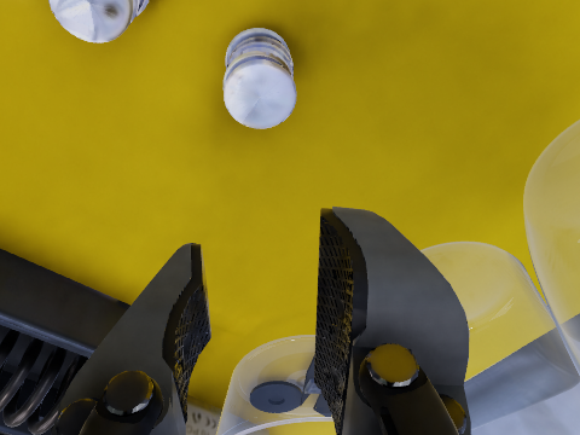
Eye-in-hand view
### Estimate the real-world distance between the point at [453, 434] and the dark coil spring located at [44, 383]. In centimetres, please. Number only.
26.7

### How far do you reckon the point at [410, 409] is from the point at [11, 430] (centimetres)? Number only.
33.9

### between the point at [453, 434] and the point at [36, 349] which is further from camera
point at [36, 349]

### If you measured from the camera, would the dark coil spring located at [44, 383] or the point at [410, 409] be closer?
point at [410, 409]

